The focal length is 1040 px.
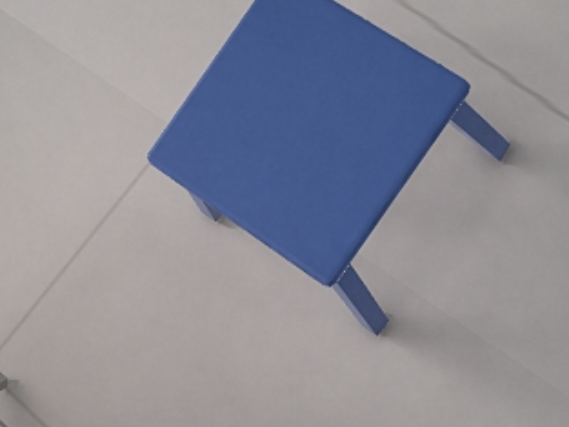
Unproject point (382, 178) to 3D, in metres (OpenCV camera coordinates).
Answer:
(0.109, -0.039, 1.146)

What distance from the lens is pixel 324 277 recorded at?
44.92 inches

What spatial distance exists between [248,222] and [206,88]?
0.173 meters

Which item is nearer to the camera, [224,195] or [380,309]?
[224,195]

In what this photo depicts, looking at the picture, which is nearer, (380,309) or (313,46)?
(313,46)

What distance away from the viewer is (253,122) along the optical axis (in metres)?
1.202

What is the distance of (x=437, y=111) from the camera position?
1146 mm

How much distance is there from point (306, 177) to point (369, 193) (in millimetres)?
76

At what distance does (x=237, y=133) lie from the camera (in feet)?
3.952

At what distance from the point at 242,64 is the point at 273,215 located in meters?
0.187

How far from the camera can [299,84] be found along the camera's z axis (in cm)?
119.7

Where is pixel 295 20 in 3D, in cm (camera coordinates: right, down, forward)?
(1.3, -22.4, 121.5)

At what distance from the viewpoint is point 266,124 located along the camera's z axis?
119.7 cm

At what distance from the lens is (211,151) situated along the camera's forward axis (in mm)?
1208

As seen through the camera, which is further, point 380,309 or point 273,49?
point 380,309

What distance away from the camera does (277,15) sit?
48.12 inches

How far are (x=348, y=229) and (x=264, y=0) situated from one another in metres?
0.297

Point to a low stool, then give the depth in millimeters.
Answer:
(264, 139), 1194 millimeters
